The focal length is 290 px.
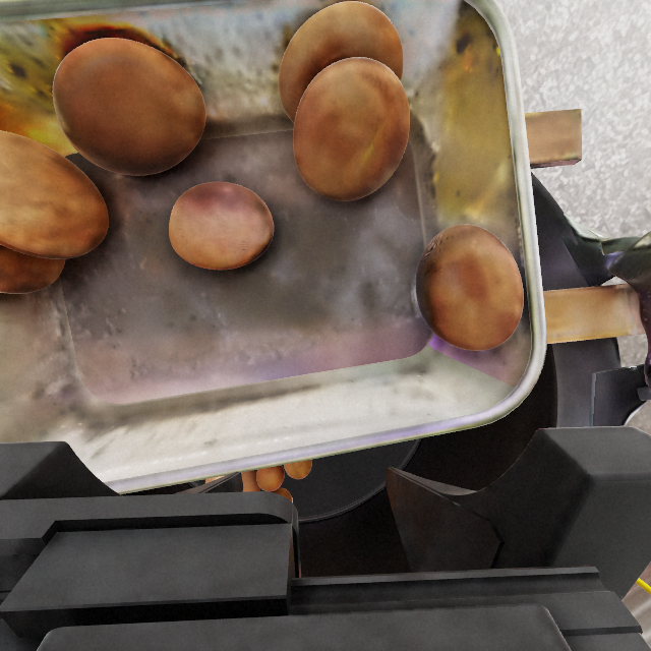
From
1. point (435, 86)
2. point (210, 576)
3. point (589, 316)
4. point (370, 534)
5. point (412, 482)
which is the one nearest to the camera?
point (210, 576)

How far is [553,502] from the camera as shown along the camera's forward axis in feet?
0.163

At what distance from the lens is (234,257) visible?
204 mm

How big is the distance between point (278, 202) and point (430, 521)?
216mm

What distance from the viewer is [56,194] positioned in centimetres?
17.6

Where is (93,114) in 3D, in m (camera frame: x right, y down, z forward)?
(-0.133, -0.121, 0.167)

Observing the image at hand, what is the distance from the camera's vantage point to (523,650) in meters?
0.026

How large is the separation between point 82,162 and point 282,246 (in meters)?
0.155

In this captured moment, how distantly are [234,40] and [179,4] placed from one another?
0.100 feet

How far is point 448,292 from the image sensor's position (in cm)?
19.6

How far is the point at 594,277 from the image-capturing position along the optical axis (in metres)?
0.258

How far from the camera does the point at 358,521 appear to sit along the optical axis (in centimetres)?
41.7

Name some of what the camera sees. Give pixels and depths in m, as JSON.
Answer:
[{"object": "brown fried food", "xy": [112, 107], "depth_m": 0.166}]

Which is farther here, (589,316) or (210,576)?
(589,316)

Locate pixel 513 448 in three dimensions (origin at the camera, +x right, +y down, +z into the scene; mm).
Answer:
(215, 140, 335)

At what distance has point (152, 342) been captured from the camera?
22.3 cm

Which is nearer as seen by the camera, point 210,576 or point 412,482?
point 210,576

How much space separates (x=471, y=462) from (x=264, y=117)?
0.432 m
